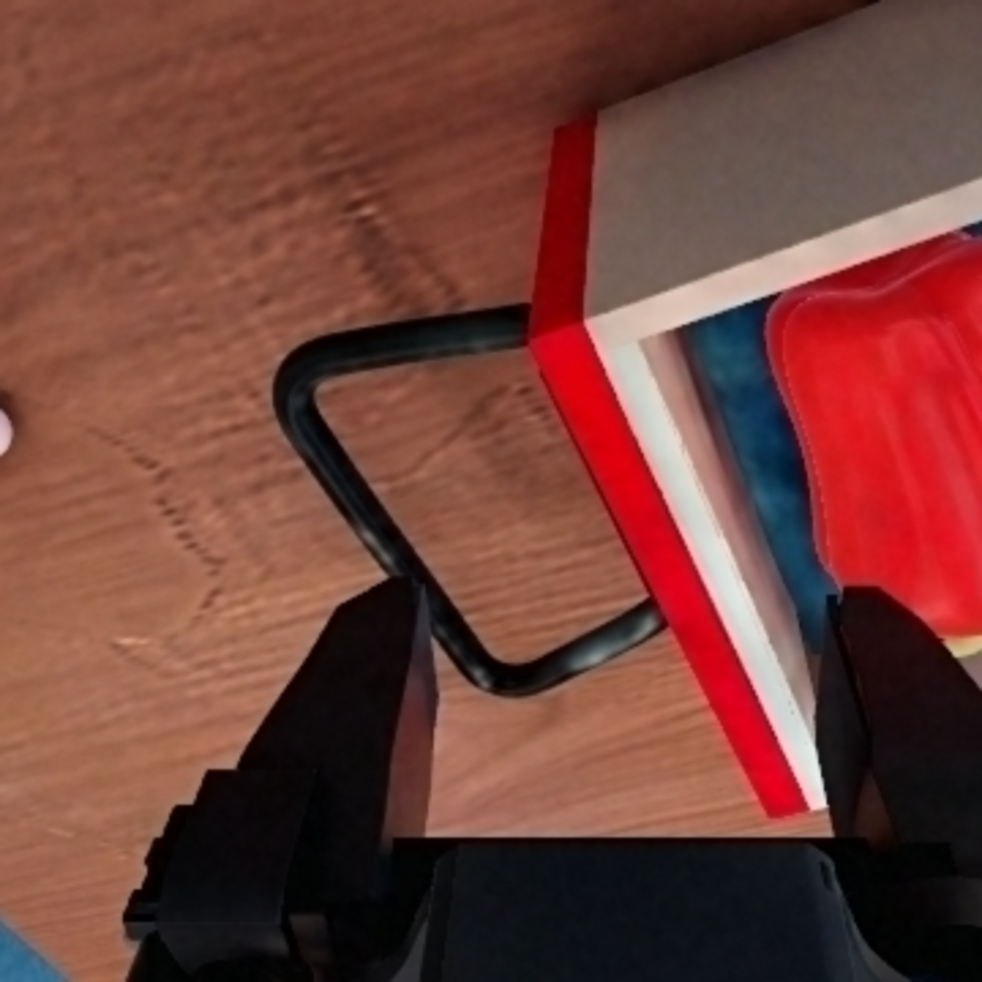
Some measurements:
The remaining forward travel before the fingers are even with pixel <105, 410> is 11 cm.
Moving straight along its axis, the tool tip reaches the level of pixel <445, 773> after 11 cm.
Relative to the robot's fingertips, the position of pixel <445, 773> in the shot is lower.
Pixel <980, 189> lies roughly 7 cm from the fingertips.
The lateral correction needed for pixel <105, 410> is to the left.
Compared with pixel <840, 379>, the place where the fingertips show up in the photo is lower.
